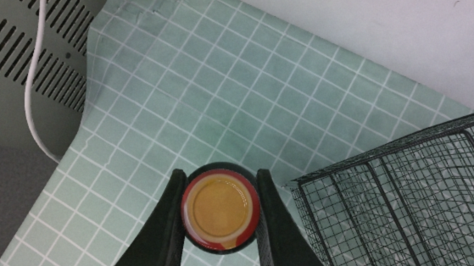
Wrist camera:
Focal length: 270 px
The TCP must translate sideways to align with the black wire rack seen at column 451, row 131, by 21.2 centimeters right.
The gripper's remaining advance to be level with the black wire rack seen at column 451, row 131 is 10.8 centimeters.
